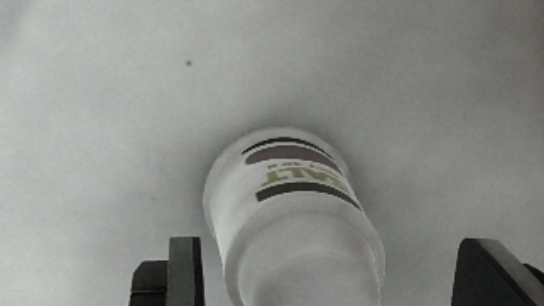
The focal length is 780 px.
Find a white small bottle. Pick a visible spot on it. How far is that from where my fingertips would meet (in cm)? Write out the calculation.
Where the fingertips would meet: pixel (321, 272), depth ≈ 17.0 cm
White small bottle: pixel (281, 178), depth ≈ 20.0 cm
Ahead = object depth − fingertip depth = 20.0 − 17.0 = 3.0 cm
Right of the fingertips ≈ -0.6 cm
Down from the fingertips ≈ -1.9 cm
Distance = √(ahead² + right² + down²) = √(3.0² + (-0.6)² + (-1.9)²) = 3.6 cm
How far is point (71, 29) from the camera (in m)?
0.223
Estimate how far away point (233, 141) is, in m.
0.234
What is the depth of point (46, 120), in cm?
23.0
